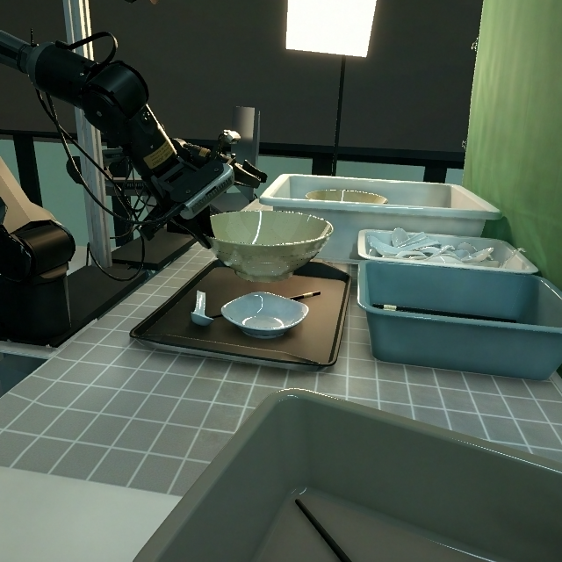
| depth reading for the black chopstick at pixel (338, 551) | 35.8 cm |
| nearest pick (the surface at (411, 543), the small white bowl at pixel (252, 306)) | the surface at (411, 543) |
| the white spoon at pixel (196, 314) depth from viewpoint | 67.5 cm |
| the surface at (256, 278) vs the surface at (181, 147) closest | the surface at (256, 278) |
